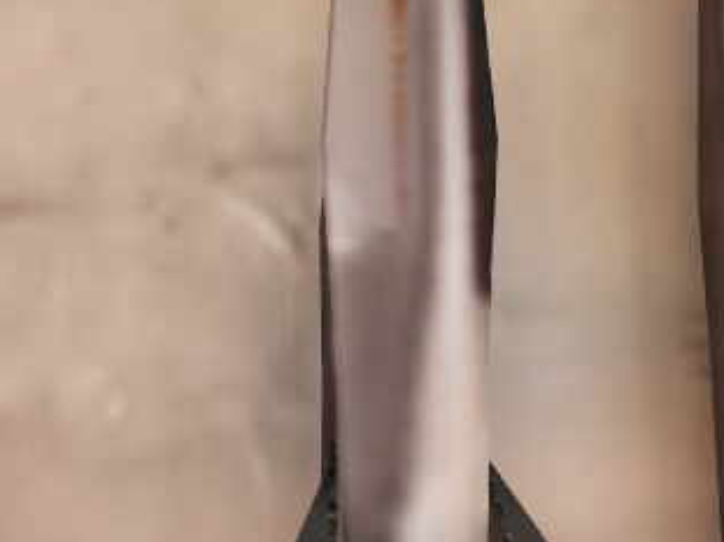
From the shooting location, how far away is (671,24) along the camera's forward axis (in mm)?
180

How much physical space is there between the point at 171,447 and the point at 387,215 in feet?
0.235

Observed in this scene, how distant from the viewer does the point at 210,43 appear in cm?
17.7

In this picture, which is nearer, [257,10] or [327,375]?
[327,375]

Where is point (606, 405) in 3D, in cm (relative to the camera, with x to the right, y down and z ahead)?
(4.1, 2.3, 16.6)

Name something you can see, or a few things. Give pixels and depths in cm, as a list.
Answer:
- grey tapered bar (403,317): 10.9 cm

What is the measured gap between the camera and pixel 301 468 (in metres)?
0.162

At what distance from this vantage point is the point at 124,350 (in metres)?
0.165

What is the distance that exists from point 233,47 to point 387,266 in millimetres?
82

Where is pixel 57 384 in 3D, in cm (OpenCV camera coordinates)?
(-5.2, 1.9, 16.3)

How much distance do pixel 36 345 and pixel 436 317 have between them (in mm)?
85

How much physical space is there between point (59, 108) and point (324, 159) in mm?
81

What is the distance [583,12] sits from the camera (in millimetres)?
180

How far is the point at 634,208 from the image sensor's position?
6.81 inches

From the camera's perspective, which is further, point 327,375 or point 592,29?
point 592,29

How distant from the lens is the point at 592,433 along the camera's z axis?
6.48 inches

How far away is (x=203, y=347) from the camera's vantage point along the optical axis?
0.166m
